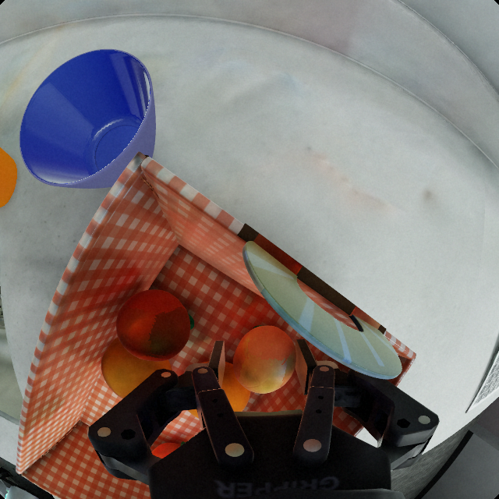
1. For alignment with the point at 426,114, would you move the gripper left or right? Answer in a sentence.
To reach the point at 426,114, the hand has to go right.
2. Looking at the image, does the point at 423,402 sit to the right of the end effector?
yes
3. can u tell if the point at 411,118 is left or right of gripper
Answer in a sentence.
To center on the point at 411,118, the arm must translate right.
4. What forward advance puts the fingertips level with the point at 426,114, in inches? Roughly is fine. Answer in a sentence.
The gripper's remaining advance to be level with the point at 426,114 is 3 inches.
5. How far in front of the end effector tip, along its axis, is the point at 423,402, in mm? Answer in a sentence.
Ignoring sideways offset, the point at 423,402 is ahead of the fingertips along the gripper's pointing direction by 86 millimeters.
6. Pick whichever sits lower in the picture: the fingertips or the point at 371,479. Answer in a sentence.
The point at 371,479 is lower in the picture.
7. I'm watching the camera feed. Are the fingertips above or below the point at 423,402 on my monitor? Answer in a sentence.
In the picture, the fingertips are above the point at 423,402.
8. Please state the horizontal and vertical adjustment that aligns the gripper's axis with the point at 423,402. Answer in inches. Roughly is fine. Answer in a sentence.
Aligning the claw with the point at 423,402 in the gripper's own frame takes 11 inches right and 7 inches down.
